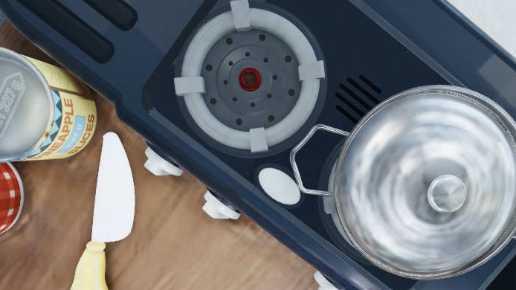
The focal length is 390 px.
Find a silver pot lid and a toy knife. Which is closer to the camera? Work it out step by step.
Silver pot lid: pixel (442, 162), depth: about 17.8 cm
Toy knife: pixel (111, 201), depth: about 27.3 cm
Comparison: 17.8 < 27.3
Closer to the camera: silver pot lid
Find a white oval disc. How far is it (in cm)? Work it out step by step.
Location: (277, 184)
Endpoints: (259, 172), (299, 199)
Span in pixels = sqrt((299 - 259)^2 + (199 - 172)^2) = 48 px
Real span: about 2.9 cm
Distance = focal length * real span / span in pixels = 390 * 2.9 / 48 = 23.6 cm
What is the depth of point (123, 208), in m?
0.275
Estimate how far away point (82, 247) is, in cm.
28.3
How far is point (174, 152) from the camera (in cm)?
23.4
